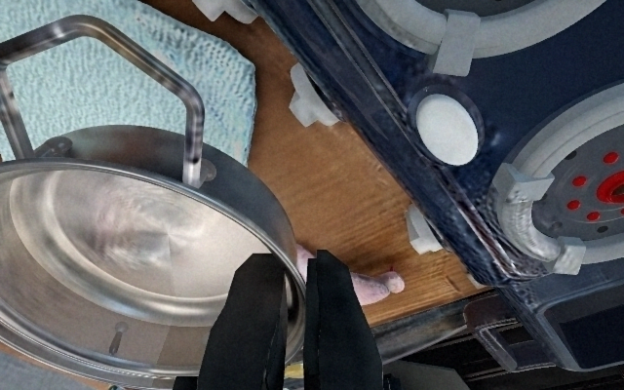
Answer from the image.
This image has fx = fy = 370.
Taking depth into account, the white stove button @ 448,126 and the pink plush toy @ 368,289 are 5 in apart.
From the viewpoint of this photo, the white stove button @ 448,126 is 5 in away.
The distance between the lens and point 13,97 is 3 in.
